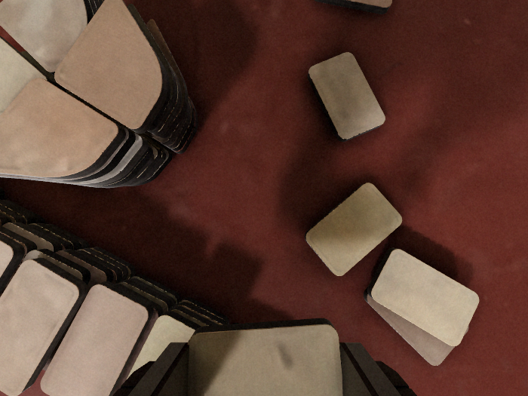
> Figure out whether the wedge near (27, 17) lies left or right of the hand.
left
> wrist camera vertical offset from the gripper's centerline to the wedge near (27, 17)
up: 13.5 centimeters
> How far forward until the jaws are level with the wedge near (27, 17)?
1.1 centimeters
